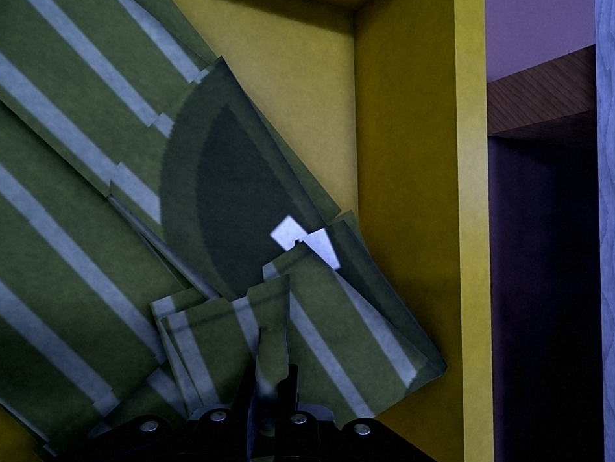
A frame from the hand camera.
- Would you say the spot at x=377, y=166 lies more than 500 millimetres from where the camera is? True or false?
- False.
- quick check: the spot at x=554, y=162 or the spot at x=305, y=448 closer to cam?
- The spot at x=305, y=448.
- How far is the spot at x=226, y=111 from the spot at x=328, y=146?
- 73 millimetres.
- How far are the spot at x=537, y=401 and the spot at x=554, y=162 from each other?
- 219 millimetres.
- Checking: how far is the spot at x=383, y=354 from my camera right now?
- 166 millimetres.
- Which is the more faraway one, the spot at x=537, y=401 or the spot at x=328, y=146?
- The spot at x=537, y=401.
